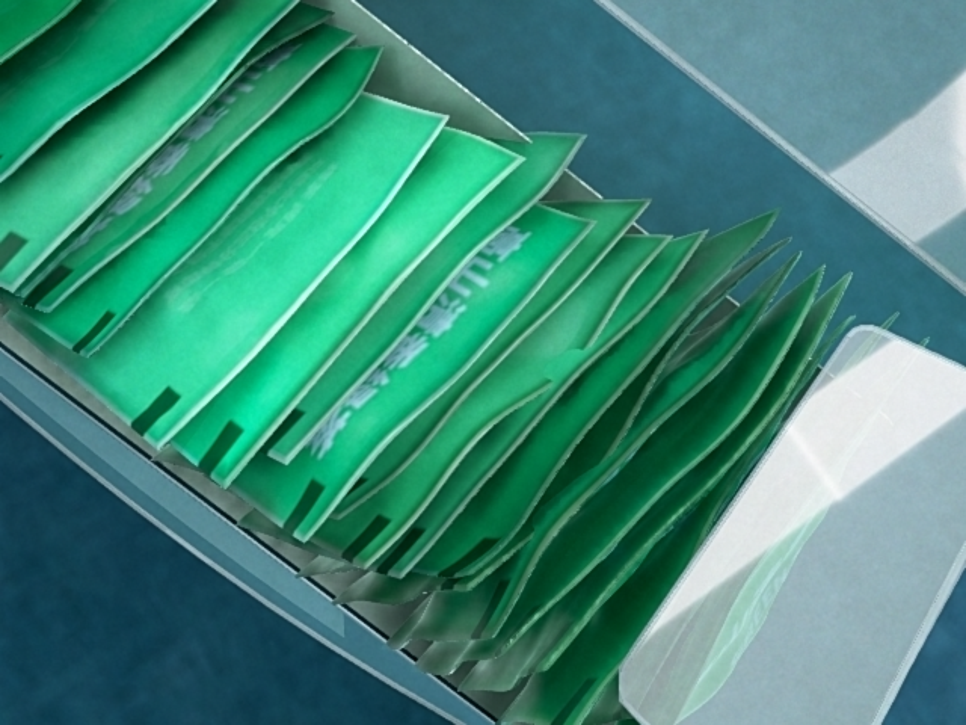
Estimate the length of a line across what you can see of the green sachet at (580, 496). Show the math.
Actual size ≈ 8.0 cm
Endpoints: (436, 641), (768, 308)
Size in pixels = √((768 − 436)² + (641 − 308)²) = 470 px
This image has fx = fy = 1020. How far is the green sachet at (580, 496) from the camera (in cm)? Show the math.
Depth = focal length × actual size / size in pixels = 1020 × 8.0 / 470 = 17.4 cm
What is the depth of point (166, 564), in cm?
22.3
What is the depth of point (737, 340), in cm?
17.1
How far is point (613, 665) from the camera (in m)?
0.154
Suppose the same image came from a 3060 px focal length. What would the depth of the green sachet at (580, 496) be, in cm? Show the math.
Depth = focal length × actual size / size in pixels = 3060 × 8.0 / 470 = 52.1 cm
